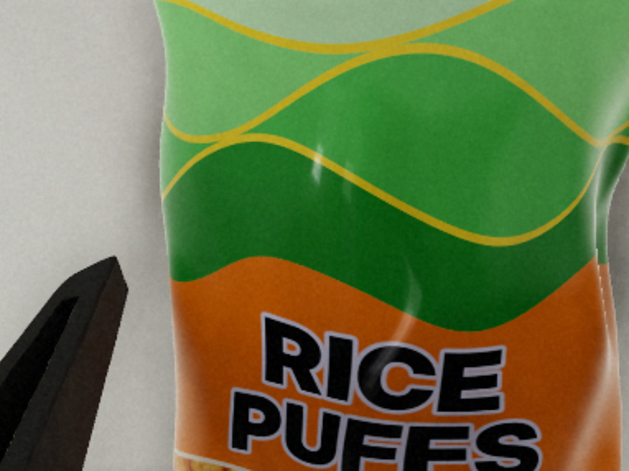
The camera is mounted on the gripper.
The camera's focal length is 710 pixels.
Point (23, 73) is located 8 centimetres from the end effector's fingertips.
